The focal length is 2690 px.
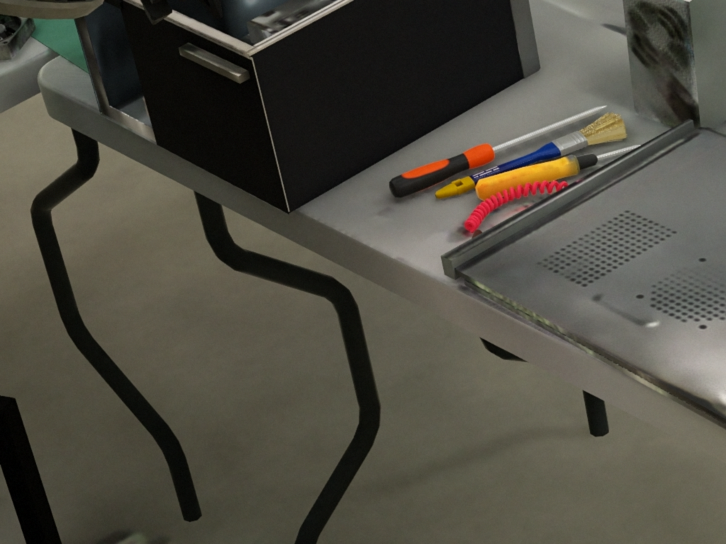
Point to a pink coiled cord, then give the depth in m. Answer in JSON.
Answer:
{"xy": [474, 222], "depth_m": 2.494}

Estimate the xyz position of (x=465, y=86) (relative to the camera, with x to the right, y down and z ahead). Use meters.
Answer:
(0.102, -0.186, 2.687)

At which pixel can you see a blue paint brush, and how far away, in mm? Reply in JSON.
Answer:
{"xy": [578, 141], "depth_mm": 2587}

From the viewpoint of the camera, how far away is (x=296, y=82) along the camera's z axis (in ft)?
8.366

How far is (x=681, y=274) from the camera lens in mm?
2359

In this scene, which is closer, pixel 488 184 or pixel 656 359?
pixel 656 359

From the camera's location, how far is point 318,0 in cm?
290.6

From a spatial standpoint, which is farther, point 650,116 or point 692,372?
point 650,116

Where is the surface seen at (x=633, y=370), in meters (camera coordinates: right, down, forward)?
(0.227, 0.082, 2.259)

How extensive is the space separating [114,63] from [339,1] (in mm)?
360

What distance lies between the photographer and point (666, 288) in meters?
2.345

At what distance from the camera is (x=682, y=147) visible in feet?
8.321

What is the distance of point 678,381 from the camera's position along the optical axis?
87.75 inches

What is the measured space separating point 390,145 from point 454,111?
0.084m

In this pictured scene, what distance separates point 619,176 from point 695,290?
0.706ft

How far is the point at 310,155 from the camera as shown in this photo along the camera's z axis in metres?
2.591

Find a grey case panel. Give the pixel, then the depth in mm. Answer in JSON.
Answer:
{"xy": [471, 285], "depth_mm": 2424}

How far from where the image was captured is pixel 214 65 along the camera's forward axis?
8.344 ft

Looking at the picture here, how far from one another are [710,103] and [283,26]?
20.74 inches

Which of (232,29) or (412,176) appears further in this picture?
(232,29)

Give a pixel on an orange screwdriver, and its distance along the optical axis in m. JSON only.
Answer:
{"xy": [466, 159], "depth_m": 2.589}
